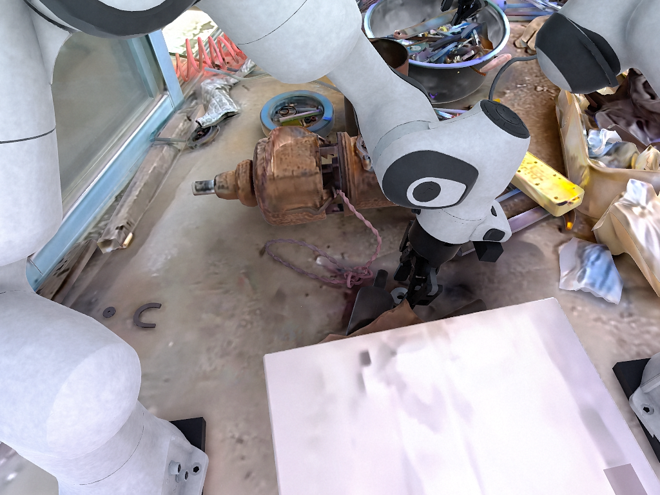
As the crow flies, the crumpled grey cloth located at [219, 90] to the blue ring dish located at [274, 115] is 18.8 centimetres.
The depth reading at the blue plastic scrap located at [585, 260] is 84.8 centimetres.
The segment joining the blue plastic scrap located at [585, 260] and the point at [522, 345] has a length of 39.4 centimetres.
